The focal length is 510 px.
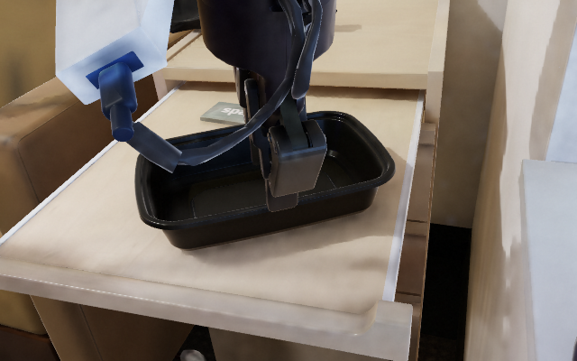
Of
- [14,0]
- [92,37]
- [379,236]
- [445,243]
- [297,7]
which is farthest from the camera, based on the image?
[445,243]

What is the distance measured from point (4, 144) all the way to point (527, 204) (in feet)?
1.970

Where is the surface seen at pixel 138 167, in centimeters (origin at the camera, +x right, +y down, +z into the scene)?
(-13.6, -1.2, 46.5)

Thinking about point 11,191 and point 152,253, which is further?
point 11,191

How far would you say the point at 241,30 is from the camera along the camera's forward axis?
0.253 metres

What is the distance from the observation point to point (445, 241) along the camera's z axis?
1.389 m

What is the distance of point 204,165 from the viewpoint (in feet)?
1.710

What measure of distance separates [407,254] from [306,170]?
0.503m

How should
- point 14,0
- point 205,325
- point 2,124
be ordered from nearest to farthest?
point 205,325
point 2,124
point 14,0

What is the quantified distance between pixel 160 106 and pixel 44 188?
0.621 feet

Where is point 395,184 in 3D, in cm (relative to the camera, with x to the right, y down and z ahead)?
(10.3, 0.4, 49.3)

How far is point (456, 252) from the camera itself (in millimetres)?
1396

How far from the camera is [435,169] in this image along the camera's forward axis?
128.4 centimetres

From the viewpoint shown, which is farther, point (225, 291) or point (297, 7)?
point (225, 291)

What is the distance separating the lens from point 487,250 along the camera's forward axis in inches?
30.26

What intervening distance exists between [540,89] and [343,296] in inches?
9.44

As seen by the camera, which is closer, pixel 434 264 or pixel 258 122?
pixel 258 122

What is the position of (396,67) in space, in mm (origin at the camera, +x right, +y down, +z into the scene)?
(135, -142, 644)

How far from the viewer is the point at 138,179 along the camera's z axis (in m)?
0.448

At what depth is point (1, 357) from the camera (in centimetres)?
98.3

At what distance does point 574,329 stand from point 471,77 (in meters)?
0.978

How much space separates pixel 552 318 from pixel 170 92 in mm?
595

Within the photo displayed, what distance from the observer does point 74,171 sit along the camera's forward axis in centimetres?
73.7
